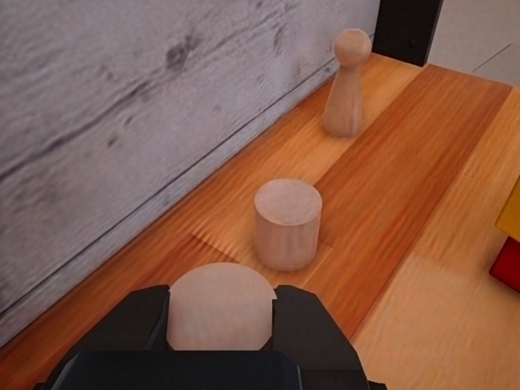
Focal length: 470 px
### sideways + vertical offset from gripper axis to the wooden cylinder at 289,212
In centimeters, please. Roughly is fine. Write numbers in words.
right by two centimetres, up by zero centimetres

### How far should the hand move laterally to line up with the wooden pin at 342,115? In centimeters, please. Roughly is fine. Write numbers in words.
right by six centimetres

### From the fingertips, how far forward (along the gripper axis) is the wooden cylinder at 289,212? In centimeters, please. Roughly is fine. Write numbers in words.
seven centimetres

